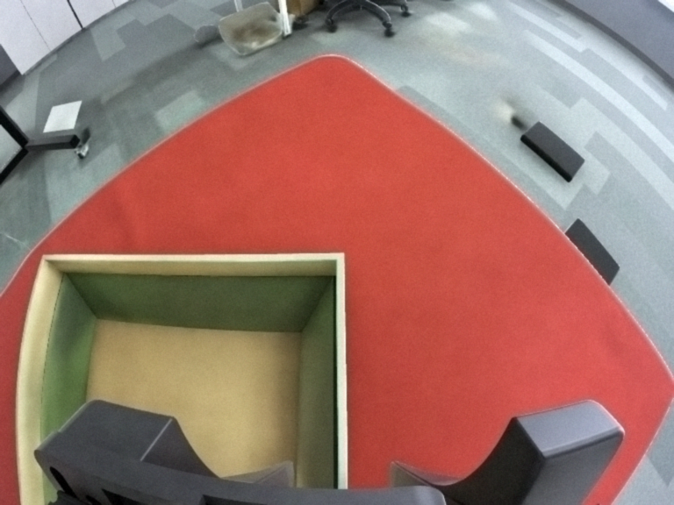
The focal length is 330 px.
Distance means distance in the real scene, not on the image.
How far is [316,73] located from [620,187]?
5.504 ft

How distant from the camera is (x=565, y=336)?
0.758 feet

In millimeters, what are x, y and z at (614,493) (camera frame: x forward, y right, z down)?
(161, 252, 219)

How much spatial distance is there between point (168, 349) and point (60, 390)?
0.378 ft

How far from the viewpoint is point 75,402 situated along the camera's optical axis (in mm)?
204

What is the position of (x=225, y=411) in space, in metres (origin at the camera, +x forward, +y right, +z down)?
(0.216, -0.083, 0.119)

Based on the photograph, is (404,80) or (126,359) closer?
(126,359)

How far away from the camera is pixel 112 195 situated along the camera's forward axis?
12.44 inches

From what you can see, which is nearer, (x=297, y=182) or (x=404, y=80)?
(x=297, y=182)

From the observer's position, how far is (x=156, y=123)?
57.87 inches

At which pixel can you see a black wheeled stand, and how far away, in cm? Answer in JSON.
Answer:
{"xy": [66, 142], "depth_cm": 127.4}

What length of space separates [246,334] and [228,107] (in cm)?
27.8

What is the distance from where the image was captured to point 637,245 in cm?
106.4

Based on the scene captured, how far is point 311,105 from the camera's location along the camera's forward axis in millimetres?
354

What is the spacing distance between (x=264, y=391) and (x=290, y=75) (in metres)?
0.37

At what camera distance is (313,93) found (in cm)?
36.4

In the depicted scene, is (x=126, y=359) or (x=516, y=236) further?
(x=516, y=236)

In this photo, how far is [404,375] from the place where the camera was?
229mm
